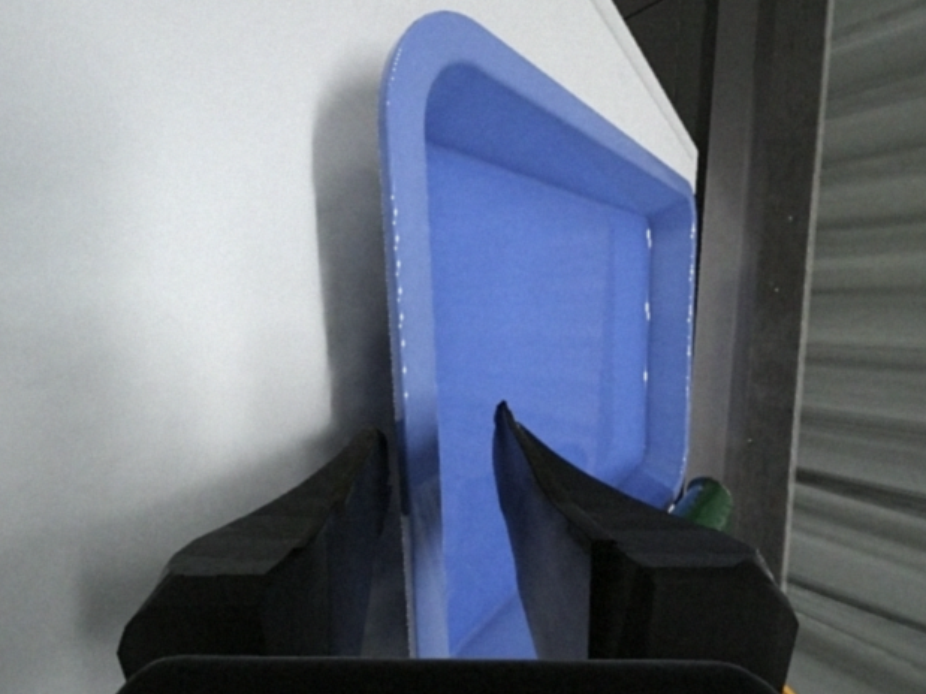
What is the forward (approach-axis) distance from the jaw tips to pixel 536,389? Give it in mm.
84 millimetres
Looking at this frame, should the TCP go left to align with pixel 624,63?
no
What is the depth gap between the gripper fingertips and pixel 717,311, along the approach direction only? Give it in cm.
31.7 centimetres
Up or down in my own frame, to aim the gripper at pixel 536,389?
down
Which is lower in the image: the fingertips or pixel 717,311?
the fingertips
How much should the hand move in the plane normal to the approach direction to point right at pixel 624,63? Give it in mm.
131 millimetres to the right, then 182 millimetres up
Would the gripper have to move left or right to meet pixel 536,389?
right
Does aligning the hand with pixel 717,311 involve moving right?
yes
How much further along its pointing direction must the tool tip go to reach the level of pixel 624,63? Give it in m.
0.213 metres
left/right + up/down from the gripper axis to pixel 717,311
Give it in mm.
313 millimetres to the right, then 17 millimetres down
